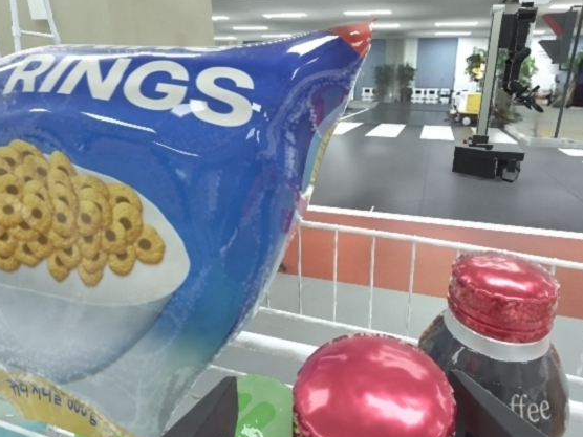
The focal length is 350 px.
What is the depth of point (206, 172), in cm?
14.5
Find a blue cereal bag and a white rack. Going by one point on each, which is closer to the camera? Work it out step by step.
Blue cereal bag: pixel (61, 197), depth ≈ 17.4 cm
White rack: pixel (15, 21), depth ≈ 127.3 cm
Comparison: 17.4 < 127.3
Closer: blue cereal bag
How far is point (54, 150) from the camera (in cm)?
16.2
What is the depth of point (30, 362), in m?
0.19
